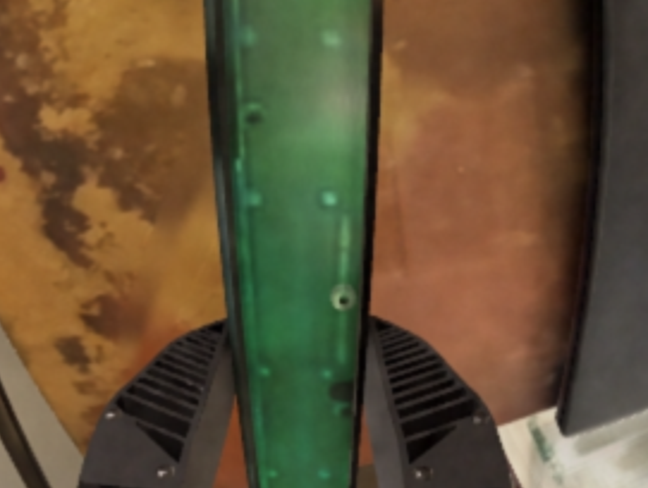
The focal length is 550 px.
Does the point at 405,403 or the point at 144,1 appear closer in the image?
the point at 405,403

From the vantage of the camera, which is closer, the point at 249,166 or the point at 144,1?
the point at 249,166

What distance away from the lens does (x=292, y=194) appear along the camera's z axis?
12.9 cm

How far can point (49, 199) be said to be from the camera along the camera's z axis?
235mm

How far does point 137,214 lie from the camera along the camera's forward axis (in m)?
0.25

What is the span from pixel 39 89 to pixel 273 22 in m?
0.15

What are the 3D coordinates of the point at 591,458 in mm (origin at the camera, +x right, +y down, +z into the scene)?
(217, 172, 384)

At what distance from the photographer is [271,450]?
17.0 centimetres

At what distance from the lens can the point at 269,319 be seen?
0.14 m

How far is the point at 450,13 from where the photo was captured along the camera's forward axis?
0.743 ft

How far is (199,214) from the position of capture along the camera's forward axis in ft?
0.83

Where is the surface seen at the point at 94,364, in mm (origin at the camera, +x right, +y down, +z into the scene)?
(-127, 67, 281)

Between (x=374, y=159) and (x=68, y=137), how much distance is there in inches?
6.51

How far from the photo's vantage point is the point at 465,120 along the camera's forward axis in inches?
9.90

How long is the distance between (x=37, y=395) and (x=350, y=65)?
1.36 meters

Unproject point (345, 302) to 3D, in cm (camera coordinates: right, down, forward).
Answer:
(0.6, 1.5, 14.1)

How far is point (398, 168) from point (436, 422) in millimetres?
158

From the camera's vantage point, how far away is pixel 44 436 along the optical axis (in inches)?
49.63

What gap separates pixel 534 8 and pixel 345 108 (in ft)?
0.55

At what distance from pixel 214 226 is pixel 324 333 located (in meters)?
0.12
